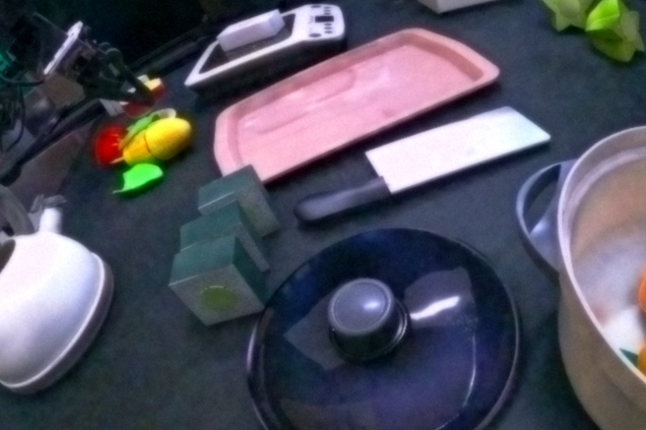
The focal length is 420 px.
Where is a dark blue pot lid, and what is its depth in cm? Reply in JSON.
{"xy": [433, 375], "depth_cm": 14.0}
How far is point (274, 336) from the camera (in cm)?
18.3
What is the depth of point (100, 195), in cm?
41.4
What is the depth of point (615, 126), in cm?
17.9
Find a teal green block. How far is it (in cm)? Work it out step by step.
Location: (214, 294)
Edge pixels: (178, 296), (258, 268)
Span in pixels = √((258 − 178)² + (296 − 268)²) = 85 px
Actual span ≈ 4.4 cm
Distance = focal length × actual span / span in pixels = 420 × 4.4 / 85 = 21.7 cm
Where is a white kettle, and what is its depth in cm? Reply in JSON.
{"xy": [60, 292], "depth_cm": 24.3}
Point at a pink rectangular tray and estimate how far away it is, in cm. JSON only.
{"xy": [301, 114], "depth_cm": 32.8}
